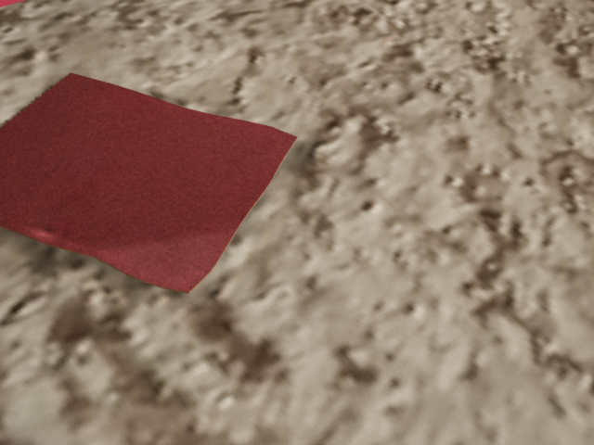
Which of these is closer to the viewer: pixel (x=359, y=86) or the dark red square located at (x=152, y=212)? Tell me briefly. The dark red square located at (x=152, y=212) sits closer.
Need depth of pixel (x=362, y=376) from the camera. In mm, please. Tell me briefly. That's 171 mm.
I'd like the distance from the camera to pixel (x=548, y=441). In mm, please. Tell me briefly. About 164 mm from the camera.
